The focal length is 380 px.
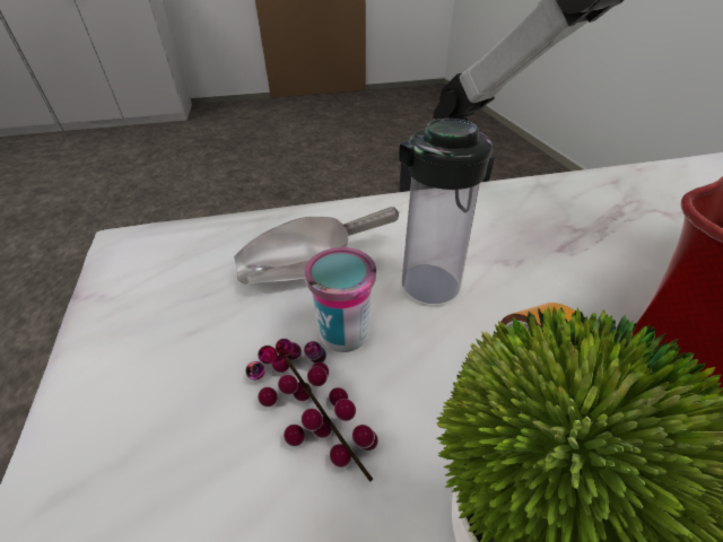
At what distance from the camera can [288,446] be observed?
1.117 feet

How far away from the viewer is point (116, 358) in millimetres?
416

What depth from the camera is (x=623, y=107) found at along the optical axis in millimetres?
1920

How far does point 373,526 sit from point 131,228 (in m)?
0.574

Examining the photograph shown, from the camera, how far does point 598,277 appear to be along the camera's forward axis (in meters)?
0.507

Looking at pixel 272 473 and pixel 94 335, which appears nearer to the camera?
pixel 272 473

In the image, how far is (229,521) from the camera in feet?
0.974

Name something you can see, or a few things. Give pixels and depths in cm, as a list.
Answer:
- dark red fruits (254,373): 37.8 cm
- silver metal scoop (284,254): 53.3 cm
- clear container (436,239): 40.6 cm

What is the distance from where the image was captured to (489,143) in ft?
1.180

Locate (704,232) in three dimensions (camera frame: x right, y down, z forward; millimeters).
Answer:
(278, -32, 307)

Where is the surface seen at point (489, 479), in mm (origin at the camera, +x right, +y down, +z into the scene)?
(49, 79, 143)

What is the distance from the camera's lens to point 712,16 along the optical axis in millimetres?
1483

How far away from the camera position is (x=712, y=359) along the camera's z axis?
355 mm

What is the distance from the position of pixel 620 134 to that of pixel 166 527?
241.2 cm

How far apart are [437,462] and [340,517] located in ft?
0.304

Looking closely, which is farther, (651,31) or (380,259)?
(651,31)

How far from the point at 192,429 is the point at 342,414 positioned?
0.485 ft
